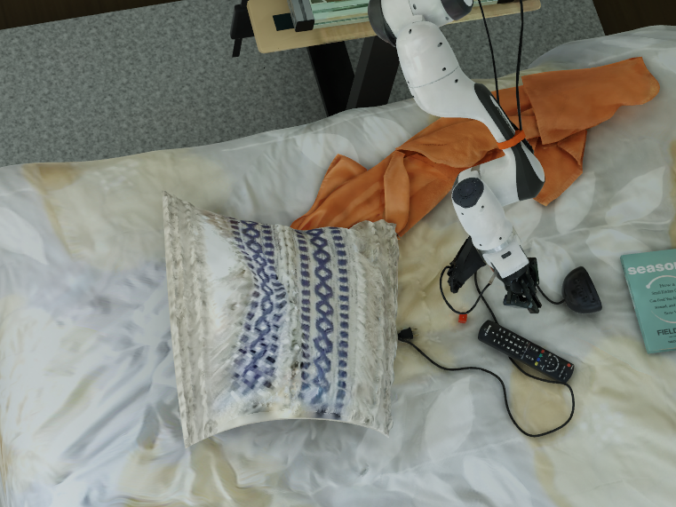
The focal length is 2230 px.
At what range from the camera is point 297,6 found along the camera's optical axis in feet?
16.09

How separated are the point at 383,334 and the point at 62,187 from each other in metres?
0.76

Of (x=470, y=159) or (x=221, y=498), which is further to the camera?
(x=470, y=159)

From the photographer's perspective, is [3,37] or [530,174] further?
[3,37]

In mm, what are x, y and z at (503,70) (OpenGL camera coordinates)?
(430, 476, -5797)

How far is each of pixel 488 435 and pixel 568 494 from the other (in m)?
0.20

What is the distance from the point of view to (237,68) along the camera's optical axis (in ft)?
18.65

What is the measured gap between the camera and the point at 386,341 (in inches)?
179.90

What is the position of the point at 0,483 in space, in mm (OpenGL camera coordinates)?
(-721, -491, -4746)

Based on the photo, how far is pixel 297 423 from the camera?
4.56 m

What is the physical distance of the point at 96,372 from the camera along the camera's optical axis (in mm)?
4545

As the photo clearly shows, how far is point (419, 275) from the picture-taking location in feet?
15.59

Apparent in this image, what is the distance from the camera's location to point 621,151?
16.212ft

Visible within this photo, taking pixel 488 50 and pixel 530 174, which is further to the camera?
pixel 488 50

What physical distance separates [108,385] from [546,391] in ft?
3.01

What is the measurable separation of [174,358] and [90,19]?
4.948ft

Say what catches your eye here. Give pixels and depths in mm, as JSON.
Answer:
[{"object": "black cord", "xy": [402, 335], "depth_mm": 4675}, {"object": "teal book", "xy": [660, 297], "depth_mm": 4783}, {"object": "black corded electronic gadget", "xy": [581, 293], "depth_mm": 4743}, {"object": "black remote control", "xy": [539, 360], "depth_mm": 4686}]

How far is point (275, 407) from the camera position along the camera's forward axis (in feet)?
14.51
